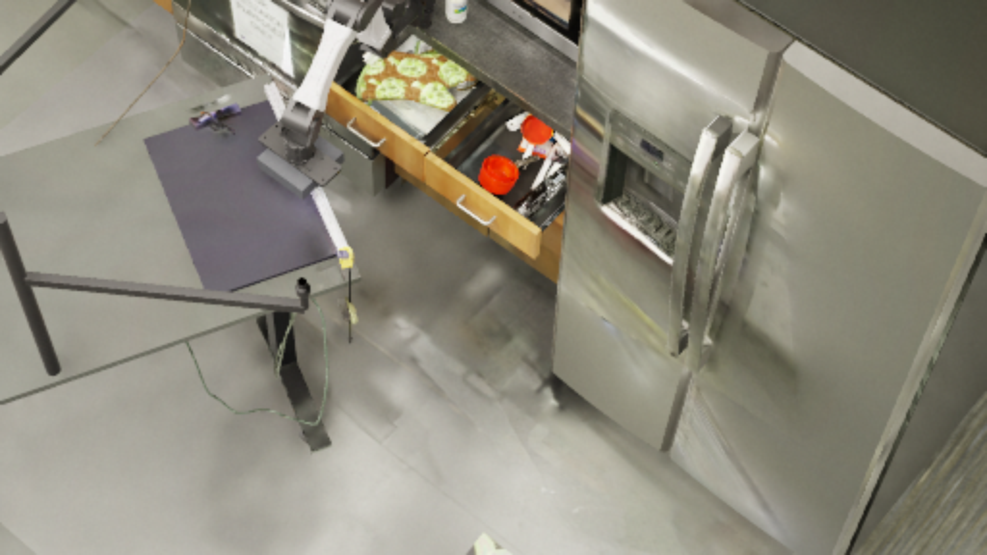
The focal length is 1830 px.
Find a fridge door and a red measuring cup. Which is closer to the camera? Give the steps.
Fridge door: at (793, 349), depth ≈ 393.1 cm
Red measuring cup: at (492, 187), depth ≈ 434.8 cm
Depths: 393.1 < 434.8
Answer: fridge door
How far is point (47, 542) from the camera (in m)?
4.656
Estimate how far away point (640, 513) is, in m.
4.746
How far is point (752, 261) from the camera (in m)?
3.814
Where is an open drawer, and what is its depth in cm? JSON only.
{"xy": [448, 174], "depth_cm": 432.0}
